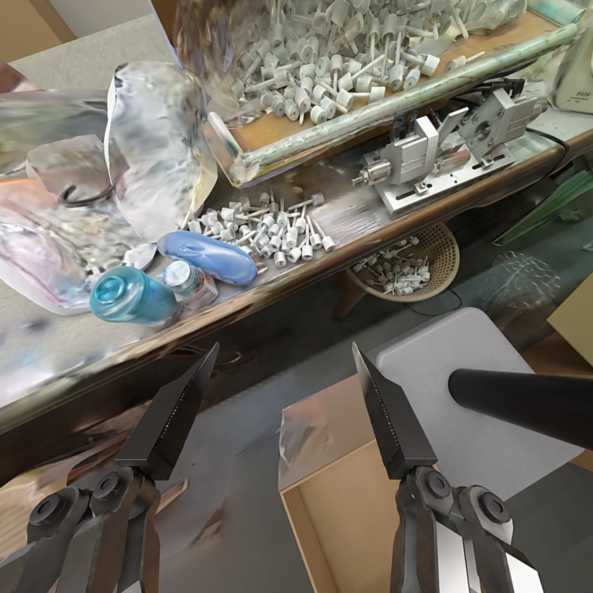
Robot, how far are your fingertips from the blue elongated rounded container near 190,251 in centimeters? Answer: 27.4
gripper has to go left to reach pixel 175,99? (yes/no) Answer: yes
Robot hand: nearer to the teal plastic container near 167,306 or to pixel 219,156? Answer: teal plastic container near 167,306
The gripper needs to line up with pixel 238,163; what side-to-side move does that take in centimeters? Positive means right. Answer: -8.2
